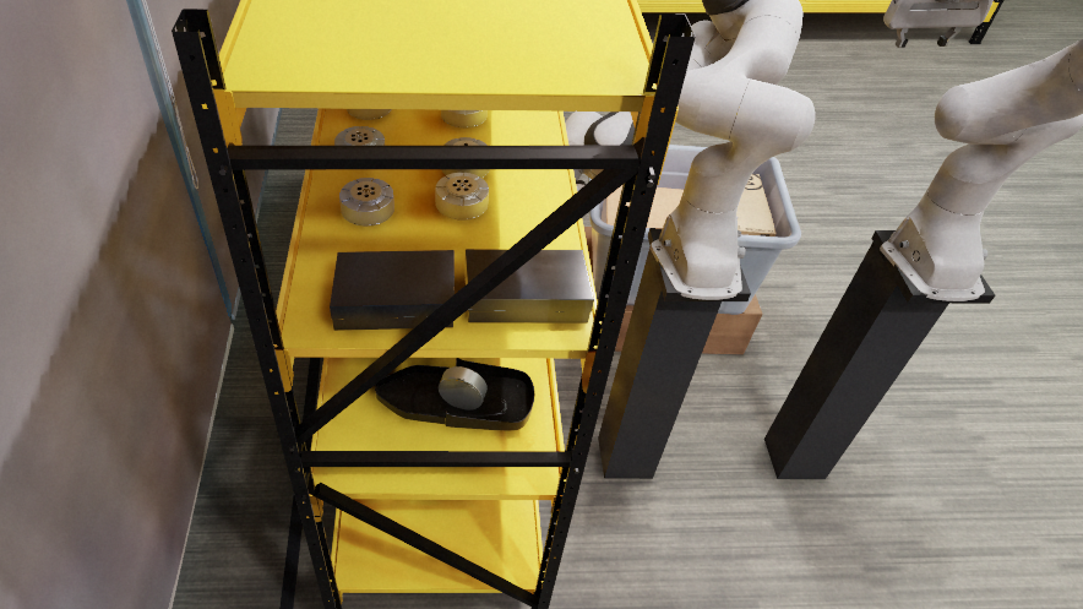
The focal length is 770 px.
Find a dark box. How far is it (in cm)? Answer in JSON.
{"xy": [419, 277], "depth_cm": 114.9}
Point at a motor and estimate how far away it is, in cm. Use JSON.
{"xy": [469, 386], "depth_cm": 149.5}
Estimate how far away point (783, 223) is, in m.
2.196
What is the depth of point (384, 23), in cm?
91.4
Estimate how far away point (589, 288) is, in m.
1.139
